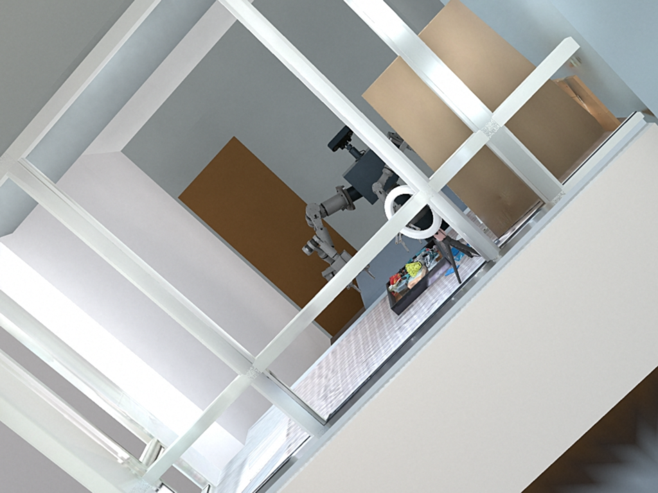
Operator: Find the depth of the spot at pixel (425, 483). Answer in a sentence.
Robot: It's about 2.38 m away.
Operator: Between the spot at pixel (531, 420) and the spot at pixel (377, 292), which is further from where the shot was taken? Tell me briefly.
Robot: The spot at pixel (377, 292), I'd say.
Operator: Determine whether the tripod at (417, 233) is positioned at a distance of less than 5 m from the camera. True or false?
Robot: true
